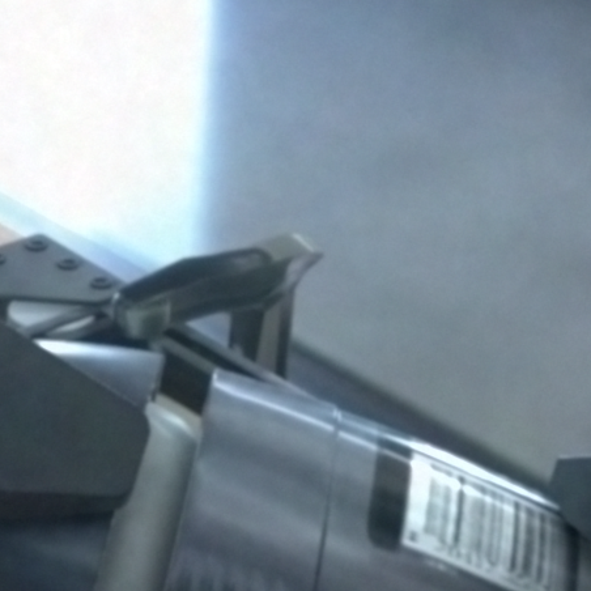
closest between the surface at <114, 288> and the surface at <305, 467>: surface at <305, 467>
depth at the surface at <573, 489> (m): 0.302
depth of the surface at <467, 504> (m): 0.302
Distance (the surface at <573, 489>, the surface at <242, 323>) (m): 0.729
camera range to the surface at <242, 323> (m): 1.029
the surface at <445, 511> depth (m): 0.300
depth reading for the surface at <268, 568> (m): 0.291
